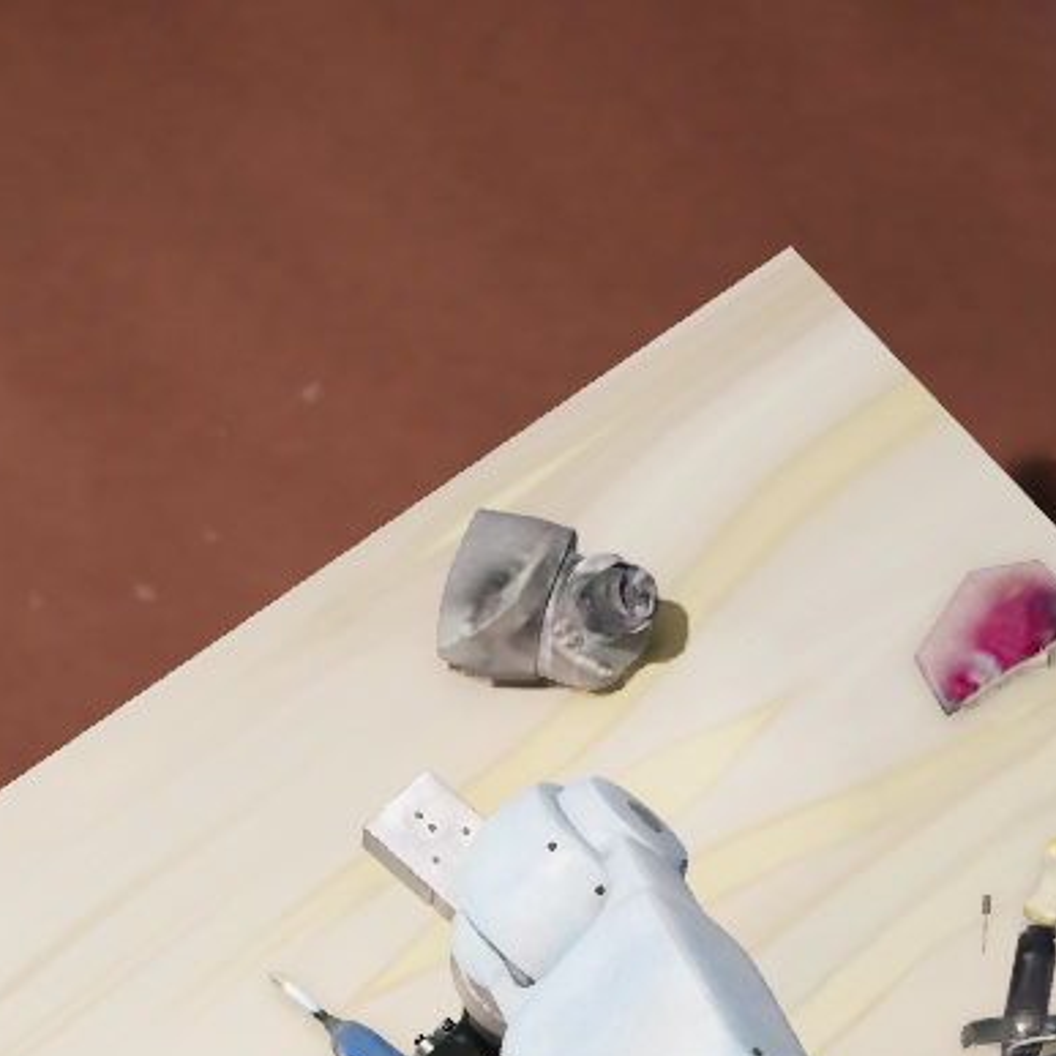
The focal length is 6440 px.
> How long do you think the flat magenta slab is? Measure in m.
Approximately 0.09 m.
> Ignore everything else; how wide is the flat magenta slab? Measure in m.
Approximately 0.05 m.
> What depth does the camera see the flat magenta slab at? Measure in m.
Approximately 3.14 m.
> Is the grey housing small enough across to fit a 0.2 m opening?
Yes.
